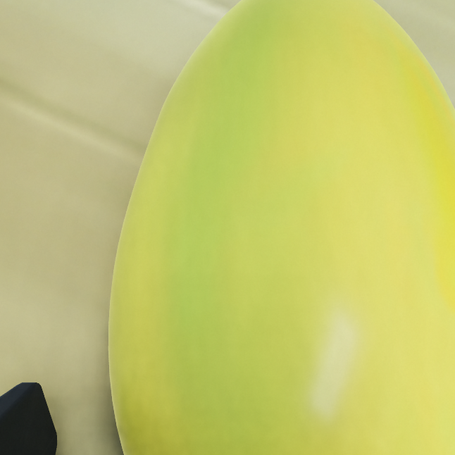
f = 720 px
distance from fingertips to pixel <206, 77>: 0.056 m
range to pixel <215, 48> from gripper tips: 0.062 m
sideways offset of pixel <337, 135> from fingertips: Right: 0.003 m
